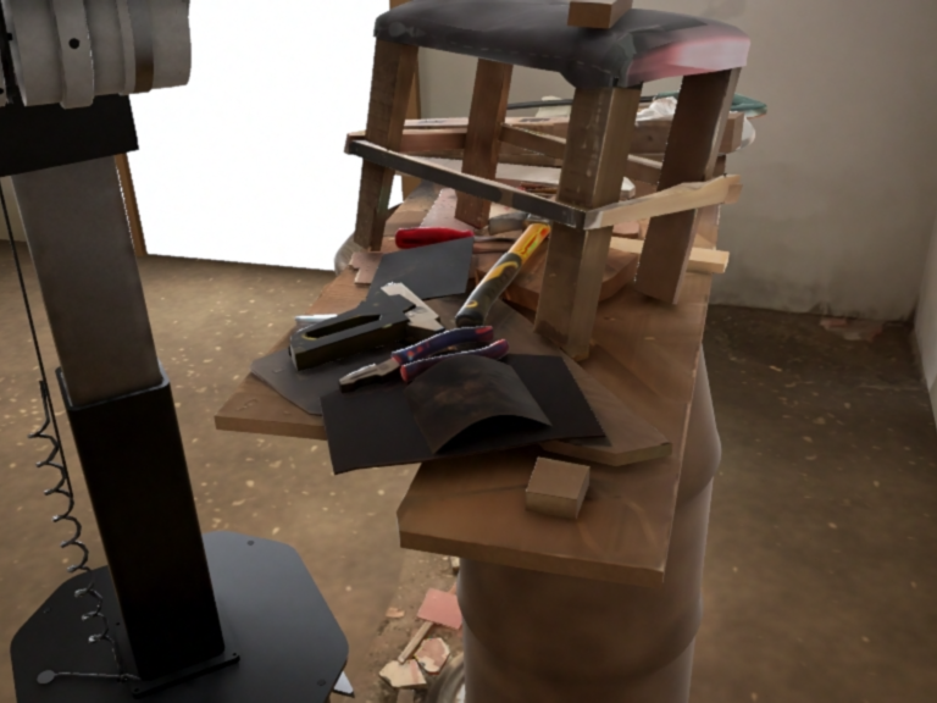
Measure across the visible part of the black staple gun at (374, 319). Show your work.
Physical span ≈ 15.2 cm
Endpoints: (290, 340), (428, 306)
Apparent span = sqrt((428 - 290)^2 + (340 - 306)^2) = 142 px
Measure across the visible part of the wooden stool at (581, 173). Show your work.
Physical span ≈ 46.0 cm
Endpoints: (344, 148), (740, 191)
Apparent span = sqrt((740 - 344)^2 + (191 - 148)^2) = 398 px
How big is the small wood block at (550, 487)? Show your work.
Physical span ≈ 4.7 cm
Endpoints: (528, 483), (585, 493)
Apparent span = sqrt((585 - 528)^2 + (493 - 483)^2) = 58 px
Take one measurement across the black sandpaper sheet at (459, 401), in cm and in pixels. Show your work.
Physical span ≈ 10.8 cm
Endpoints: (412, 413), (524, 385)
Apparent span = sqrt((524 - 412)^2 + (413 - 385)^2) = 115 px
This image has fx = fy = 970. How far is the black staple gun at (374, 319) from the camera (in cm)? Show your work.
Distance from the camera = focal length * physical span / apparent span = 970 * 15.2 / 142 = 103.8 cm
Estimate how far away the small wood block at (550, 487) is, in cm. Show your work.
Distance from the camera = focal length * physical span / apparent span = 970 * 4.7 / 58 = 78.6 cm
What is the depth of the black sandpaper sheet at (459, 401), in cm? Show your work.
Distance from the camera = focal length * physical span / apparent span = 970 * 10.8 / 115 = 91.1 cm
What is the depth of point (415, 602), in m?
2.019
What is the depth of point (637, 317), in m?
1.056
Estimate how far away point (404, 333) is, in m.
1.014
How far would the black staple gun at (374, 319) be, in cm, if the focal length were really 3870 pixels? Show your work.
Distance from the camera = focal length * physical span / apparent span = 3870 * 15.2 / 142 = 414.3 cm
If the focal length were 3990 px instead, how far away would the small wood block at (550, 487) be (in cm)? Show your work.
Distance from the camera = focal length * physical span / apparent span = 3990 * 4.7 / 58 = 323.3 cm
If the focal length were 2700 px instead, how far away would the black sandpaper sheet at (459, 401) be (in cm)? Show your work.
Distance from the camera = focal length * physical span / apparent span = 2700 * 10.8 / 115 = 253.6 cm
